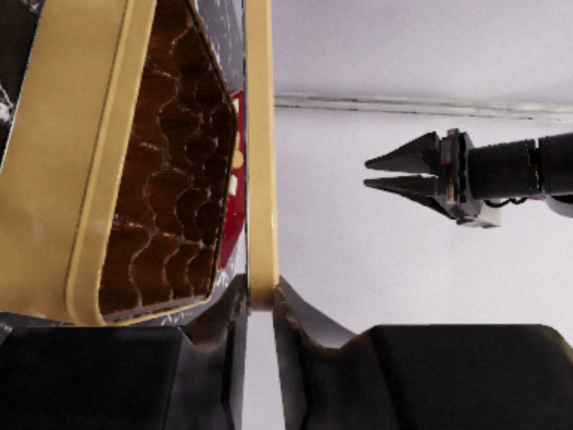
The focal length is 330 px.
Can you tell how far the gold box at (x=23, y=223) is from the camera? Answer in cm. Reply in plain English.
The camera is separated from the gold box at (x=23, y=223) by 12.8 cm.
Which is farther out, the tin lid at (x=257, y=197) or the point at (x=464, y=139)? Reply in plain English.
Ranking the tin lid at (x=257, y=197) and the point at (x=464, y=139) by depth, the farther comes out as the point at (x=464, y=139).
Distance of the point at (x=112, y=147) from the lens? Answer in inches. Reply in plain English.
Along the camera's viewing axis, the point at (x=112, y=147) is 5.2 in out.
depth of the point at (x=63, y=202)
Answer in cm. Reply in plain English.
Measured from the camera, the point at (x=63, y=202) is 12.9 cm away.
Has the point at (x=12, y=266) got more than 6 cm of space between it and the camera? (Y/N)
Y
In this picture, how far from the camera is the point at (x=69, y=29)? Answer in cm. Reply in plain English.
Measured from the camera, the point at (x=69, y=29) is 14.4 cm away.
